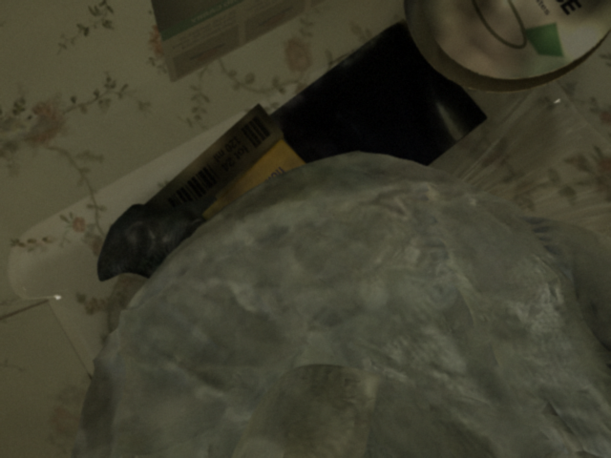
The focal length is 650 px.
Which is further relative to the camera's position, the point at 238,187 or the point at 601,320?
the point at 238,187

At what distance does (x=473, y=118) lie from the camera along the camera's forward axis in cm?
51.7

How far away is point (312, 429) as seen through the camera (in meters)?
0.193

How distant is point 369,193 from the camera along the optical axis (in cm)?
37.4

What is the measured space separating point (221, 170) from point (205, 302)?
0.437 feet

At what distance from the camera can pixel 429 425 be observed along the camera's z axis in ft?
0.840

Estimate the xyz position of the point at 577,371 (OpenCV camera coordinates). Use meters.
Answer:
(0.103, 0.054, 0.248)

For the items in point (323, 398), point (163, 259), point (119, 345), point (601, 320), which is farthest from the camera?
point (163, 259)

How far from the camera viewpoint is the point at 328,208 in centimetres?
36.9

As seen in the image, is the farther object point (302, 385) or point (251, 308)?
point (251, 308)

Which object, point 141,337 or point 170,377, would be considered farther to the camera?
point 141,337

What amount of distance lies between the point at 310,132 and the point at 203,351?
22.8 centimetres

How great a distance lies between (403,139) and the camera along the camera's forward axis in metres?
0.514

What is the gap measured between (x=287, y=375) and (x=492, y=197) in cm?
19.2

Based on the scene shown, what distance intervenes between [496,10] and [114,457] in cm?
35.9

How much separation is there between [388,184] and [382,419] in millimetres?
156

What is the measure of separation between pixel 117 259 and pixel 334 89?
0.712 feet

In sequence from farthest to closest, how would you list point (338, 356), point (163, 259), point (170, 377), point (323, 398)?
point (163, 259), point (170, 377), point (338, 356), point (323, 398)

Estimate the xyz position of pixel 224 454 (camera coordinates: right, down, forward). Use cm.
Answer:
(-3.3, 9.2, 26.4)

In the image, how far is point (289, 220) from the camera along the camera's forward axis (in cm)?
37.2

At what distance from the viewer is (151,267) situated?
0.444 metres

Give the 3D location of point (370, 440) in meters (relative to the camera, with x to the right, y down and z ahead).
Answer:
(0.026, 0.084, 0.258)

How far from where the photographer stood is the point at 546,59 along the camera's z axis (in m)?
0.415
